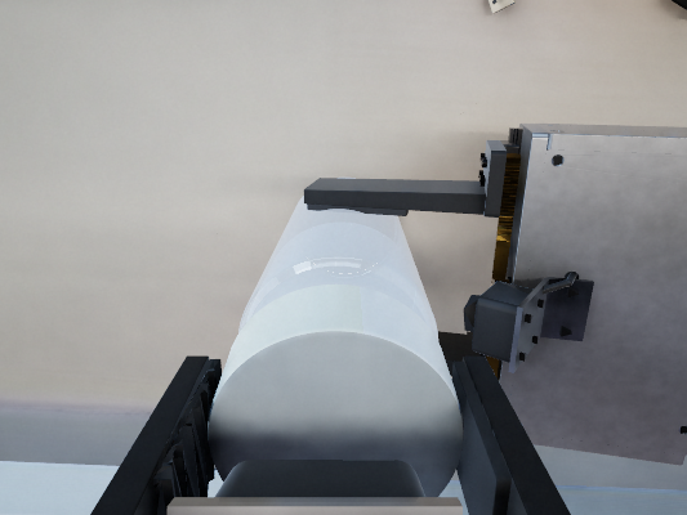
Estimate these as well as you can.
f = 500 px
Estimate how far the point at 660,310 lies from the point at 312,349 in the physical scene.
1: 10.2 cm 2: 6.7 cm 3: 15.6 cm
3: 15.6 cm

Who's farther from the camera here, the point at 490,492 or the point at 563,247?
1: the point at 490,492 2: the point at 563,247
2: the point at 563,247

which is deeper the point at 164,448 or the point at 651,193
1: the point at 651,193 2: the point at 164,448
1: the point at 651,193

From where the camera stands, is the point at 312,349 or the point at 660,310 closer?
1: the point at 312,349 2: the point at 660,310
1: the point at 312,349

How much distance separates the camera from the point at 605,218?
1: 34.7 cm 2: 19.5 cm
2: 19.5 cm

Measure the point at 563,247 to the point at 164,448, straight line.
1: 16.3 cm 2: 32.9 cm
1: 16.3 cm

